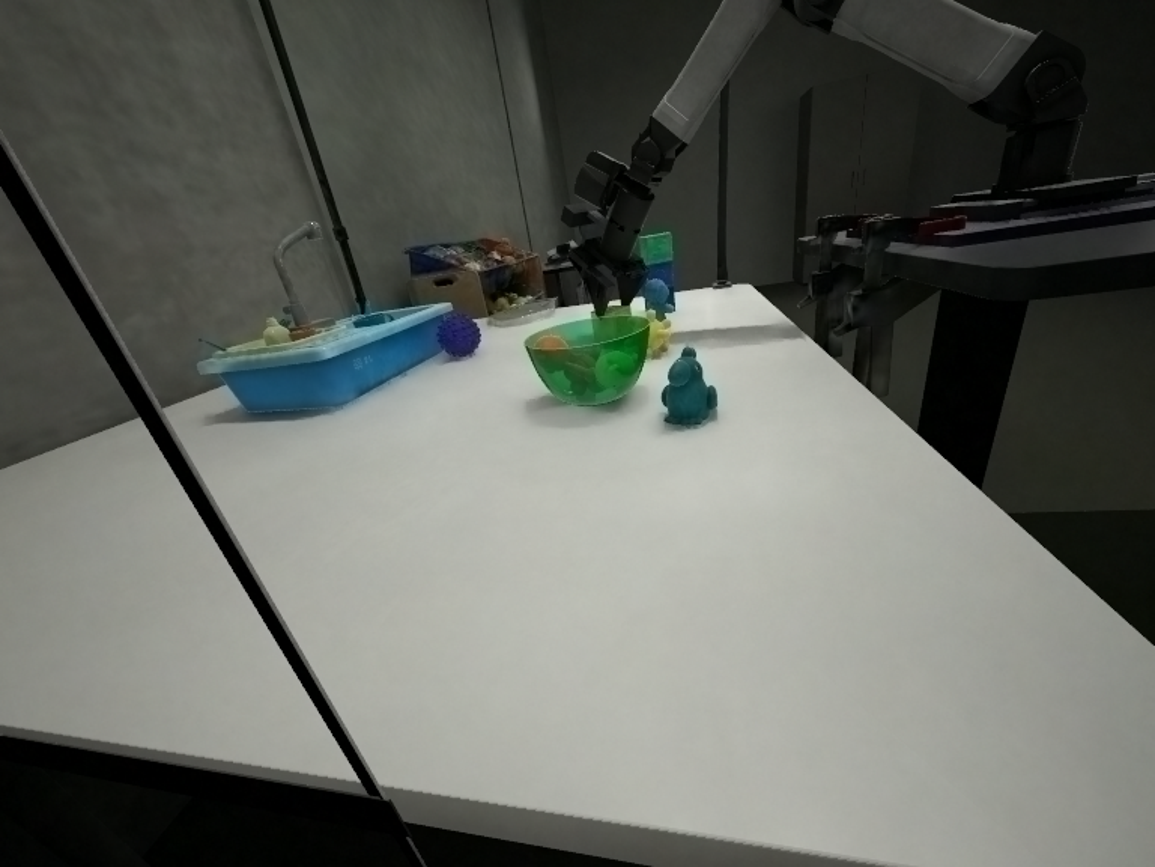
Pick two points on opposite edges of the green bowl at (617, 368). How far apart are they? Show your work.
Physical size: about 12.7 cm
Edge pixels: (537, 373), (646, 351)
Size in the image = sqrt((646 - 537)^2 + (373 - 351)^2) = 111 px
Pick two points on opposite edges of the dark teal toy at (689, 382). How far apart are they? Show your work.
Physical size: about 7.5 cm
Edge pixels: (689, 348), (689, 424)
Size in the image = 424 - 348 = 76 px
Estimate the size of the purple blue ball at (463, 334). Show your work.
Physical size: about 8.5 cm
Edge pixels: (436, 334), (480, 334)
Size in the image = 480 - 436 = 44 px
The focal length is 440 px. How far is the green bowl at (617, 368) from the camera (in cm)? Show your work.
Distance = focal length * physical size / size in the image = 440 * 12.7 / 111 = 50.3 cm
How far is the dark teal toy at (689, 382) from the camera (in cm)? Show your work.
Distance = focal length * physical size / size in the image = 440 * 7.5 / 76 = 43.4 cm
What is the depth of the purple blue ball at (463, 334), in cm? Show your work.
Distance = focal length * physical size / size in the image = 440 * 8.5 / 44 = 85.0 cm
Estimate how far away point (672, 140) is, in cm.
61.7
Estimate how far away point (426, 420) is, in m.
0.58
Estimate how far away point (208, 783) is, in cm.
20.7
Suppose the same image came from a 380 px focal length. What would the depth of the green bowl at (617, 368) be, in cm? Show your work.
Distance = focal length * physical size / size in the image = 380 * 12.7 / 111 = 43.5 cm
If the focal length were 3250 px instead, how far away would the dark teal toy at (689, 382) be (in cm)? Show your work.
Distance = focal length * physical size / size in the image = 3250 * 7.5 / 76 = 320.7 cm
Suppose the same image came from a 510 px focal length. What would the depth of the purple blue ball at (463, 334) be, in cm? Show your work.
Distance = focal length * physical size / size in the image = 510 * 8.5 / 44 = 98.5 cm
